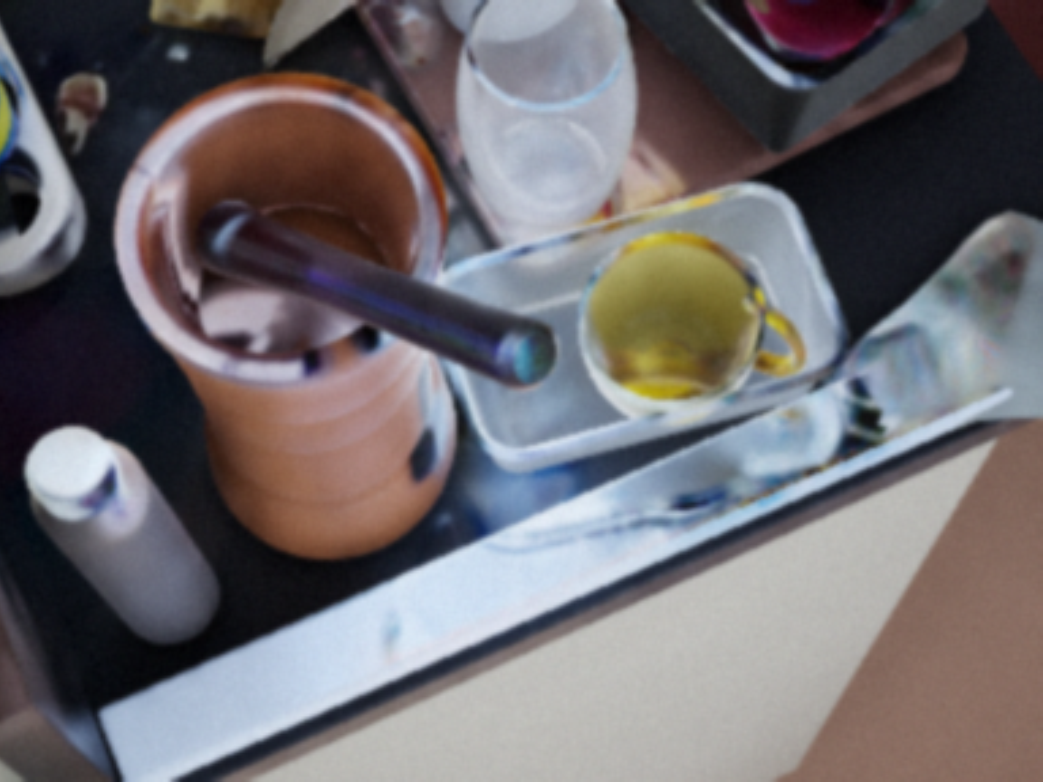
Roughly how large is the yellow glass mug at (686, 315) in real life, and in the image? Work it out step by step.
True size ≈ 8.7 cm
Endpoints: (581, 352), (759, 291)
Size in pixels = sqrt((759 - 581)^2 + (352 - 291)^2) = 188 px
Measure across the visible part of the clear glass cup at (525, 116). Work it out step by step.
True size ≈ 8.0 cm
Endpoints: (456, 116), (634, 116)
Size in pixels = 634 - 456 = 178 px
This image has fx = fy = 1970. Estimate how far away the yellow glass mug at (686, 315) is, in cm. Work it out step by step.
Depth = focal length * true size / size in pixels = 1970 * 8.7 / 188 = 91.2 cm
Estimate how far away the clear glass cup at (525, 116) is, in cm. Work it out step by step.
Depth = focal length * true size / size in pixels = 1970 * 8.0 / 178 = 88.5 cm
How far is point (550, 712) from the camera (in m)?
1.176
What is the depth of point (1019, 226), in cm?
94.5
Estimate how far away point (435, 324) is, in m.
0.698
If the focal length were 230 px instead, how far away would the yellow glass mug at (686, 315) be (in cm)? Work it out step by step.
Depth = focal length * true size / size in pixels = 230 * 8.7 / 188 = 10.6 cm
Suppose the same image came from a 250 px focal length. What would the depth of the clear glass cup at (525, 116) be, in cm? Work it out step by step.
Depth = focal length * true size / size in pixels = 250 * 8.0 / 178 = 11.2 cm
